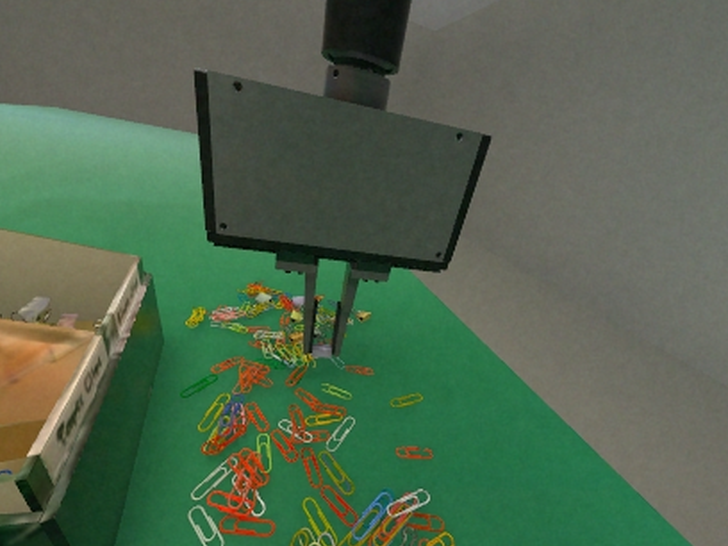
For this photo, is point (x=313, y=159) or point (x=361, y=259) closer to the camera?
Point (x=313, y=159).
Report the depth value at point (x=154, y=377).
0.217 m.
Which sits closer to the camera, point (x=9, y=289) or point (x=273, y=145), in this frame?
Point (x=273, y=145).
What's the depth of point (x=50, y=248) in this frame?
0.195 m.
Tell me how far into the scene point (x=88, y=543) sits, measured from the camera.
0.105 m.
